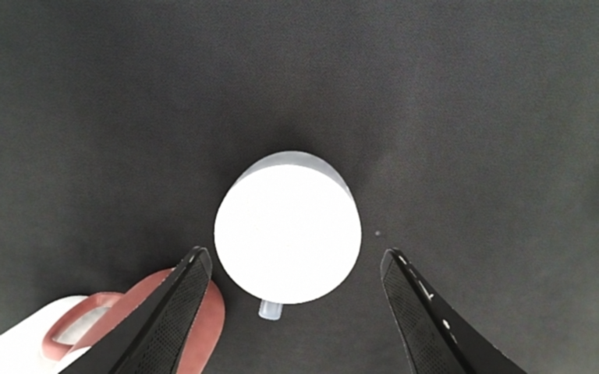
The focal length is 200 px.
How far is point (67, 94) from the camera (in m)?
0.18
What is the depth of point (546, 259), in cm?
20.3
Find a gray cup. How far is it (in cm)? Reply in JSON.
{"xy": [313, 243], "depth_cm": 18.3}
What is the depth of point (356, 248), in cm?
10.8
